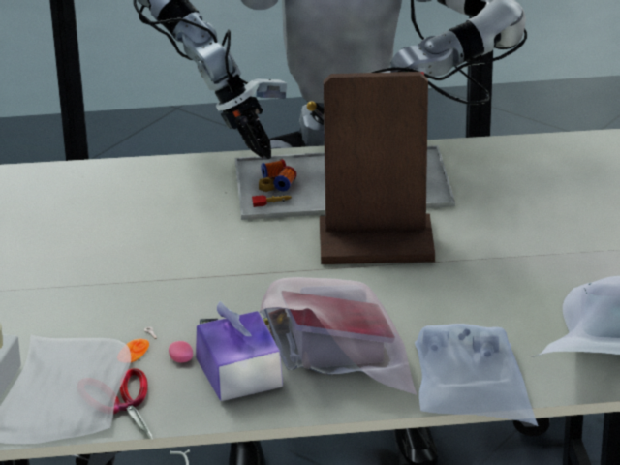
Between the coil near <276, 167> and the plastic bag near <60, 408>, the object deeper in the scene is the coil.
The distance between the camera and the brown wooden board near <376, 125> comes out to 2.94 metres.
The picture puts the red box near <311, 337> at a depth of 2.70 metres.
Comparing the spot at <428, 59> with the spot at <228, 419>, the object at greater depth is the spot at <428, 59>.
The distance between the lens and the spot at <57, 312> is 2.88 metres.
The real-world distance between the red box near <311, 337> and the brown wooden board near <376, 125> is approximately 0.41 metres.
